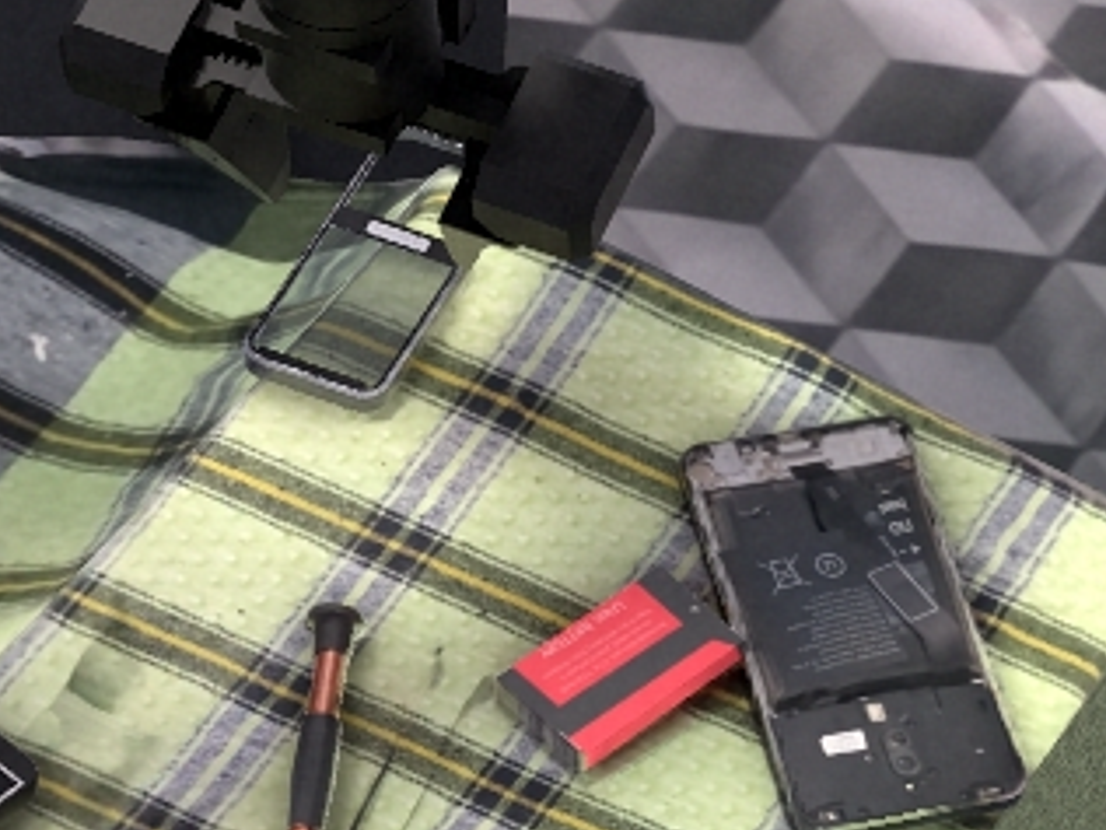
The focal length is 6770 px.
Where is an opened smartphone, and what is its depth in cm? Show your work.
Position in the image: (792, 527)
Edge pixels: (742, 663), (964, 588)
Size in pixels = √((964 - 742)² + (663 - 588)²) = 234 px
True size ≈ 7.9 cm
Distance = focal length · true size / size in pixels = 6770 · 7.9 / 234 = 228.6 cm
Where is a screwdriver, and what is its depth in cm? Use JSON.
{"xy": [323, 625], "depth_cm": 215.7}
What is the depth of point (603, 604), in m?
2.171
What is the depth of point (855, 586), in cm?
218.4
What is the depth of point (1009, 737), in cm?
214.9
